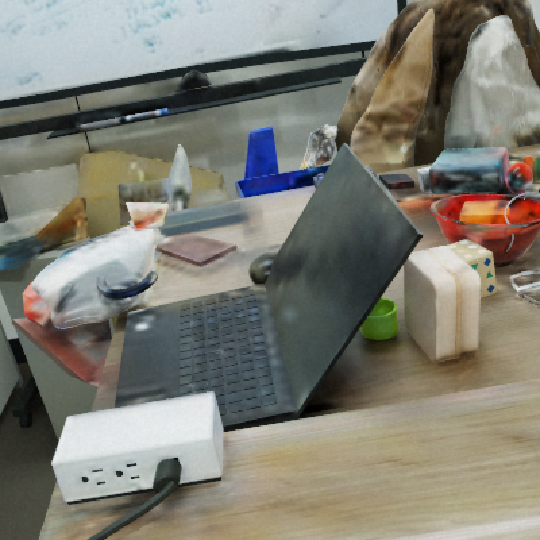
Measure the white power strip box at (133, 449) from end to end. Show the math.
Physical size ~ 14.7 cm
Edge pixels: (51, 463), (222, 435)
Apparent size = sqrt((222 - 51)**2 + (463 - 435)**2) = 173 px
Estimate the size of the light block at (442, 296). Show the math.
Physical size ~ 12.9 cm
Edge pixels: (442, 246), (442, 361)
Apparent size = 361 - 246 = 115 px
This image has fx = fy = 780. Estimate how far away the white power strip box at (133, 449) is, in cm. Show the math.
Depth = focal length * physical size / apparent size = 780 * 14.7 / 173 = 66.3 cm
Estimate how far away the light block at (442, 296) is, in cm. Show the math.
Depth = focal length * physical size / apparent size = 780 * 12.9 / 115 = 87.5 cm
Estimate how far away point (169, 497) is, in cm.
65.5
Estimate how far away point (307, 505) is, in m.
0.61
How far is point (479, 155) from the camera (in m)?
1.27
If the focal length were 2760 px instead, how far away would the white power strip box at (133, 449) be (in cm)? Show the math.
Depth = focal length * physical size / apparent size = 2760 * 14.7 / 173 = 234.5 cm
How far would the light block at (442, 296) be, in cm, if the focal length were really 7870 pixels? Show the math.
Depth = focal length * physical size / apparent size = 7870 * 12.9 / 115 = 882.8 cm
